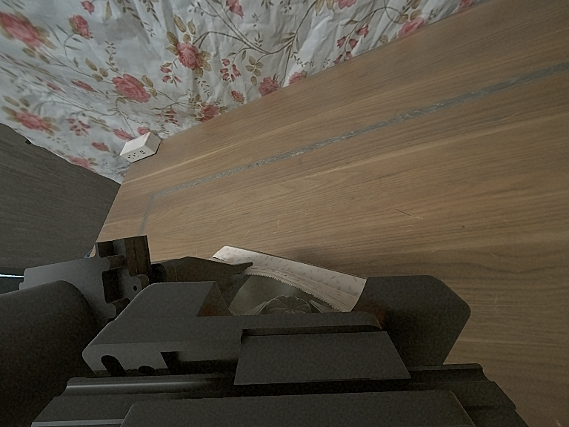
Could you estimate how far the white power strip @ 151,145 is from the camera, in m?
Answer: roughly 0.663 meters
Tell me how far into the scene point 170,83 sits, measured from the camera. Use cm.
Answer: roughly 49.4 centimeters
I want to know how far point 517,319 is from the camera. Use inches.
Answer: roughly 7.9 inches
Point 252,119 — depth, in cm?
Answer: roughly 53.7 centimeters
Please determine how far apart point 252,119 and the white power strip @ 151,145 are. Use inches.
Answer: roughly 16.4 inches
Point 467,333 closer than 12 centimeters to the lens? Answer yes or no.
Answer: no
